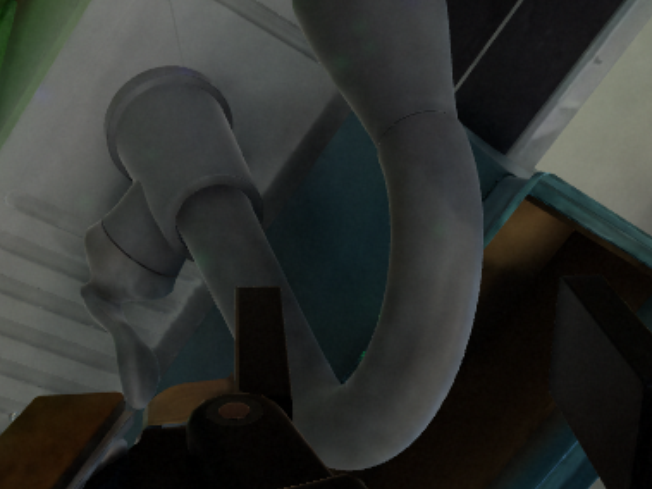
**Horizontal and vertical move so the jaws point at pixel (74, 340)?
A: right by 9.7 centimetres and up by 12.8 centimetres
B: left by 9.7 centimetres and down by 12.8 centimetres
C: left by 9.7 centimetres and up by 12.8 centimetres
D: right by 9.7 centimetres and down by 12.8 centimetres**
B

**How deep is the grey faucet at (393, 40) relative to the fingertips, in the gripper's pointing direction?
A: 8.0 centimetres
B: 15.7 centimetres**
A

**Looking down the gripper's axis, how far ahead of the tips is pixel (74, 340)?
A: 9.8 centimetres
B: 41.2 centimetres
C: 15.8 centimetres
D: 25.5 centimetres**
D

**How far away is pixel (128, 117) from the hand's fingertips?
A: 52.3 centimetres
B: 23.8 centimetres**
B

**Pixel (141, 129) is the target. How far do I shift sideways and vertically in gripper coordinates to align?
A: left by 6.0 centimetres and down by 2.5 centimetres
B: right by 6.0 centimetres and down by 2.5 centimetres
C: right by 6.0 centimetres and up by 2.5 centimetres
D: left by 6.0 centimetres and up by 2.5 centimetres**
A

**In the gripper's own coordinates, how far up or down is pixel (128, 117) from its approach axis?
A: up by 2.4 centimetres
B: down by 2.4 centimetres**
B

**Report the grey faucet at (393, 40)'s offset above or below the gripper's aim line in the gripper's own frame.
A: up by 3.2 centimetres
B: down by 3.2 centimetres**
A

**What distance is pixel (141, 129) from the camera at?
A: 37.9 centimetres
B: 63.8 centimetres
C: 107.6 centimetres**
A

